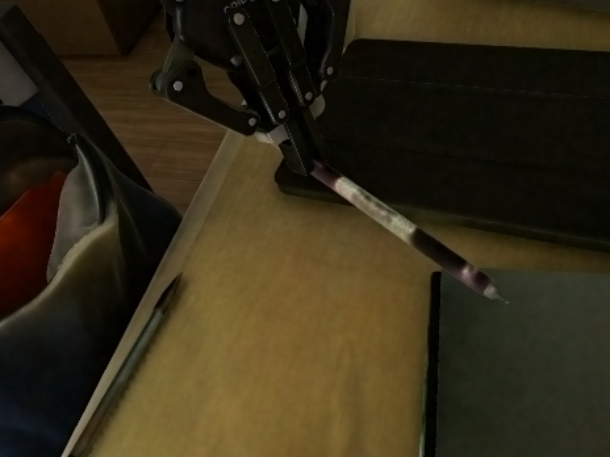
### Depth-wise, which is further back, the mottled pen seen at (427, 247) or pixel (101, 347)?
pixel (101, 347)

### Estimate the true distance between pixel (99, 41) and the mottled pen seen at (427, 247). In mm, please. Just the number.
1987

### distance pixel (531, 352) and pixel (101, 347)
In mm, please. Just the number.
284

